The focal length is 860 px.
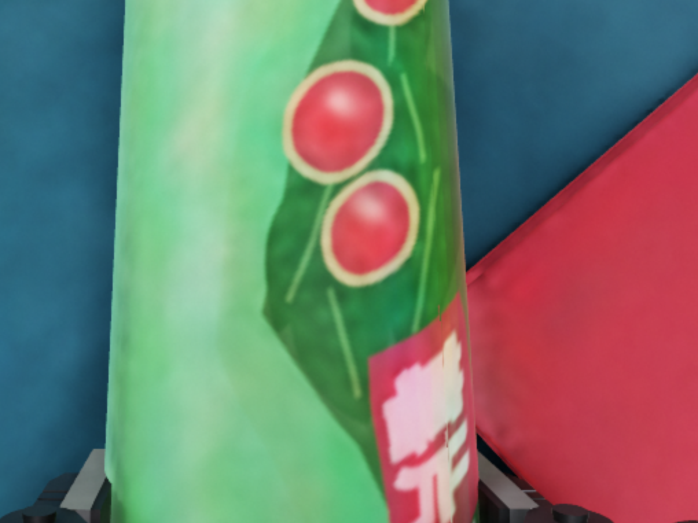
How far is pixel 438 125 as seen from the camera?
156 mm

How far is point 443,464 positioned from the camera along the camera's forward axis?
0.140 metres

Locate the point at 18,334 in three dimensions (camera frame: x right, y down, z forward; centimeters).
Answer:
(-8.0, 1.8, 20.0)

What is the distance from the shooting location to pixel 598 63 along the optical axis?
21.4cm

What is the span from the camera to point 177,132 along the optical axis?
0.143 meters

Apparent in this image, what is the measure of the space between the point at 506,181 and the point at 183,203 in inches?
3.69

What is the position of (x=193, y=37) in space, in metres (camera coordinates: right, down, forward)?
(-0.027, -0.039, 0.146)

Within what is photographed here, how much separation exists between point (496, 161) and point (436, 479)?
9.4cm

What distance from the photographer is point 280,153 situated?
13.8 cm

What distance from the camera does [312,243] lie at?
0.445 ft

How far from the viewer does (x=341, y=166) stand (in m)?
0.139

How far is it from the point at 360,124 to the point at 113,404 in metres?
0.064

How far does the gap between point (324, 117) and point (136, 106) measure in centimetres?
3.7

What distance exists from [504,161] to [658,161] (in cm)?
3.2

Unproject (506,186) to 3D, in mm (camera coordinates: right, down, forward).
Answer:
(36, -18, 208)

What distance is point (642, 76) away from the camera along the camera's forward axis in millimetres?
213

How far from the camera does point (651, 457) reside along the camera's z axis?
18.6 centimetres
